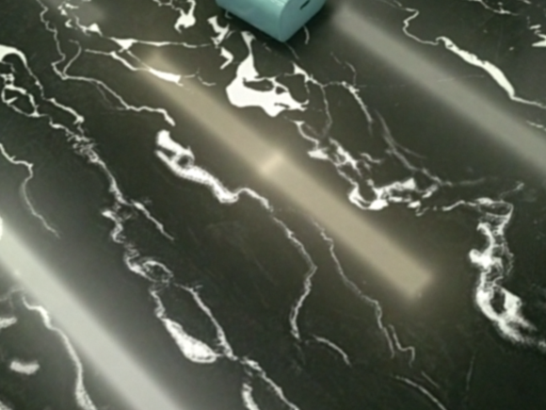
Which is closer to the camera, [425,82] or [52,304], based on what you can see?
[52,304]

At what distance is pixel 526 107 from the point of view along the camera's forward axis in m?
0.362

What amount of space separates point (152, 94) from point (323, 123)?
3.32 inches

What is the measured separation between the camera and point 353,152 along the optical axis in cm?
34.8

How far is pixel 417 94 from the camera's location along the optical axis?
0.366 meters

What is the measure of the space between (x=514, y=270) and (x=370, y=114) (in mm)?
98

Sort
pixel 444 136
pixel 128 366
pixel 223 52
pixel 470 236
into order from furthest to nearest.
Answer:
1. pixel 223 52
2. pixel 444 136
3. pixel 470 236
4. pixel 128 366

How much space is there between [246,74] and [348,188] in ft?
0.266

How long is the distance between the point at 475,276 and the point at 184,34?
188 millimetres

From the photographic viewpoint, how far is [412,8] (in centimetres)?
39.7

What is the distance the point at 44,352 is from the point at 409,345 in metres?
0.144

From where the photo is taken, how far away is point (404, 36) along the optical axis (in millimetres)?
386

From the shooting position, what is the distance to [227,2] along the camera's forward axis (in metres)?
0.381

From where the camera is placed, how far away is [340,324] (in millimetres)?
304

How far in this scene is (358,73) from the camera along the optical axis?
1.223ft

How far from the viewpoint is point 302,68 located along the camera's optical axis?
1.228 feet

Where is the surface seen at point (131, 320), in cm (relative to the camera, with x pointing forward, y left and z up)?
(30.3, 5.7, -4.7)

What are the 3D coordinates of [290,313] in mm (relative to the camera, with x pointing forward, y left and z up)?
(306, -7, -44)

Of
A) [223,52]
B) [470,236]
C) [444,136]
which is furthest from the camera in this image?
[223,52]

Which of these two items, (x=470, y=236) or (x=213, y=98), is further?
(x=213, y=98)

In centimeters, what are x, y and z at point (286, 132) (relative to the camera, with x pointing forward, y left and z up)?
(35.4, -0.6, 3.4)

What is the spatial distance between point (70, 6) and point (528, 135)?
0.792ft

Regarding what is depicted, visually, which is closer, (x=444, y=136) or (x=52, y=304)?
(x=52, y=304)
